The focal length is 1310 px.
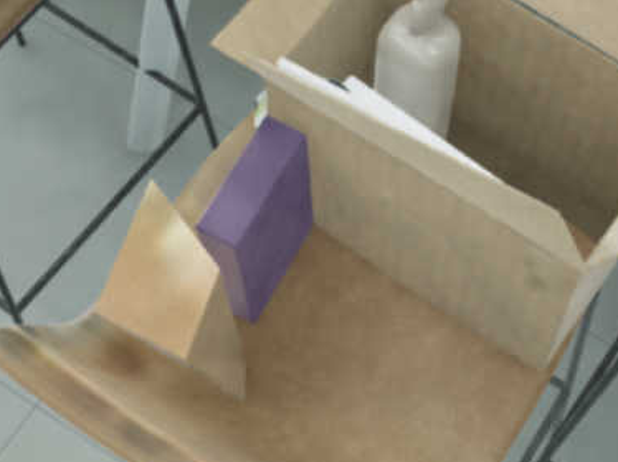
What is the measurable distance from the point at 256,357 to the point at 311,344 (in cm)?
5.9

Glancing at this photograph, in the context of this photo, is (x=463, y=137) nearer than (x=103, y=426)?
No

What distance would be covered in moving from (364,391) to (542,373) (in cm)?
18.2

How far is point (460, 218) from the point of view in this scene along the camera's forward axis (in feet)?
3.84

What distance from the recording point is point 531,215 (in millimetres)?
1050

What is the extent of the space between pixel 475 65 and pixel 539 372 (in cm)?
32.2

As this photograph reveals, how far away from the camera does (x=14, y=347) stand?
3.594ft

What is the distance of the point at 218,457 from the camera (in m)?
1.13

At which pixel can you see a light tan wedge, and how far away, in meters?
(171, 268), 1.133 meters

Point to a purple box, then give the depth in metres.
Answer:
(240, 225), 1.184 metres

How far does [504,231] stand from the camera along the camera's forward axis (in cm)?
113.2

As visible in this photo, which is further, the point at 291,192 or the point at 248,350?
the point at 248,350

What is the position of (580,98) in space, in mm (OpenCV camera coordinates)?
(264, -129, 1282)

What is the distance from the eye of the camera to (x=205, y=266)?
1.13 m

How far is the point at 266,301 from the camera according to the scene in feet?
4.51

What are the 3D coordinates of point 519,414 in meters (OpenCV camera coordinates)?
(0.211, 0.185, 1.313)

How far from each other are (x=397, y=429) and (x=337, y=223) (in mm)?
224

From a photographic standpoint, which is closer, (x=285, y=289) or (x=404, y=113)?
(x=404, y=113)

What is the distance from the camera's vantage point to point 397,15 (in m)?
1.28

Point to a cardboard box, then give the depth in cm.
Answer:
(612, 147), 131.5 cm
